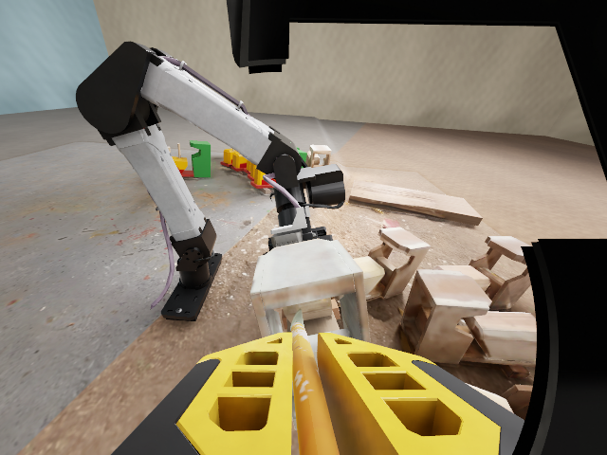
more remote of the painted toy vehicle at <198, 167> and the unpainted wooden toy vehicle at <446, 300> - the painted toy vehicle
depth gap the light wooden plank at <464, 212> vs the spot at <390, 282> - 44.2 cm
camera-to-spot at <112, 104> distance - 27.1 cm
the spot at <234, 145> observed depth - 34.0 cm
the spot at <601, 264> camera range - 1.3 cm
